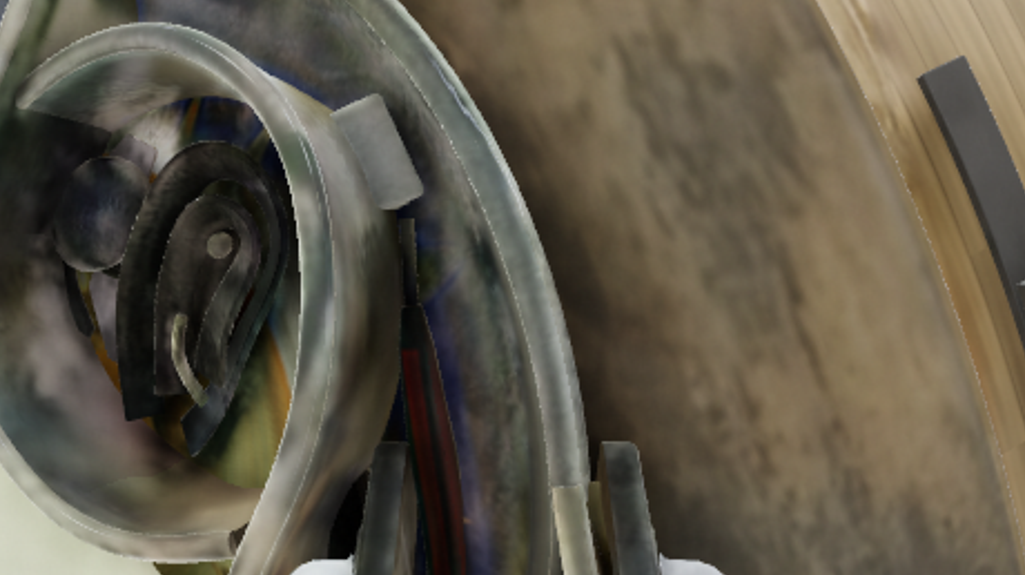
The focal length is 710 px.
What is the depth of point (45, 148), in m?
0.14
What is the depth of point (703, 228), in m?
0.14
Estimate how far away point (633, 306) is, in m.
0.15
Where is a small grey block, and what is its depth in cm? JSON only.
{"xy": [395, 181], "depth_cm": 12.5}
